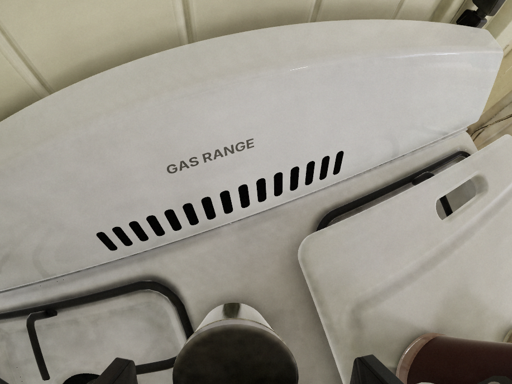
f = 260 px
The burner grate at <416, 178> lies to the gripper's right.
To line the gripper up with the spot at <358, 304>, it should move 0.067 meters to the right and 0.014 meters up.
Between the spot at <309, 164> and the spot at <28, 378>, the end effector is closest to the spot at <309, 164>.
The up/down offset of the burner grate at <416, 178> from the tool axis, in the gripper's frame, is 0.096 meters up.
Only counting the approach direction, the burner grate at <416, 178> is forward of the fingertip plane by 0.091 meters.
